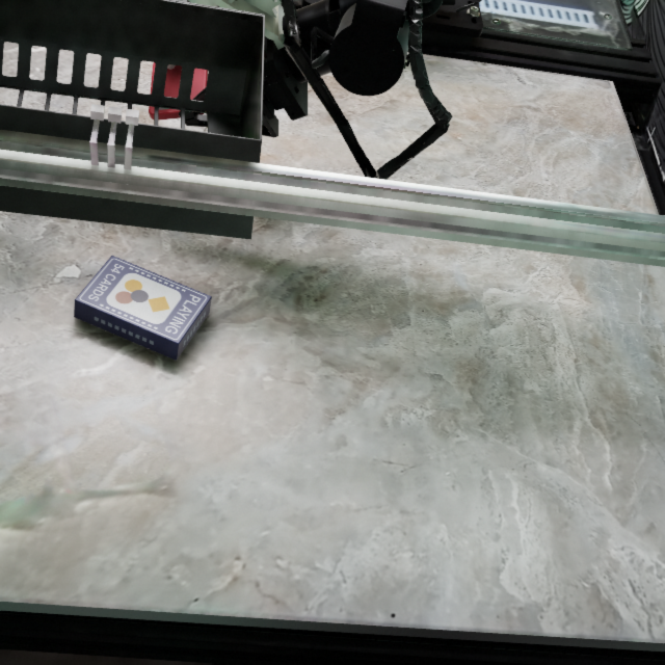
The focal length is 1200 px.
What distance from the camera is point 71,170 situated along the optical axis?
1.585ft

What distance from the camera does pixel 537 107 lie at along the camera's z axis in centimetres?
126.7

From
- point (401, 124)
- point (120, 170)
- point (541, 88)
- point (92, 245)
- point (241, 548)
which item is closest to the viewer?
point (120, 170)

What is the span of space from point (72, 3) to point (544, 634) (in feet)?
1.693

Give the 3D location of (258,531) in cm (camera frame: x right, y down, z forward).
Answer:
(-5.2, 13.9, 83.6)

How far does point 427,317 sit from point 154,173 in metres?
0.550

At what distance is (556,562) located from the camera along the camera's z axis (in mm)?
864

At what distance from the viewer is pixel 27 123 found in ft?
1.637

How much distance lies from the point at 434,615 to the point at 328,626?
0.242ft

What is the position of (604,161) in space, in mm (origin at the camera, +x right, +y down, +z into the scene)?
(277, -174, 1221)

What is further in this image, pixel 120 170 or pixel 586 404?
pixel 586 404

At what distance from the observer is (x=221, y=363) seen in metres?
0.938

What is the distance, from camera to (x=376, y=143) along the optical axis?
3.842 ft

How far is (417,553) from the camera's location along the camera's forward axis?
0.848 metres

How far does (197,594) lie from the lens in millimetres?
793

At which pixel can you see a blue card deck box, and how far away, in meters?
(132, 295), 0.942 meters

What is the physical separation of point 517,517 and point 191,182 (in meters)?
0.484

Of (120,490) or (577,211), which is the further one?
(120,490)
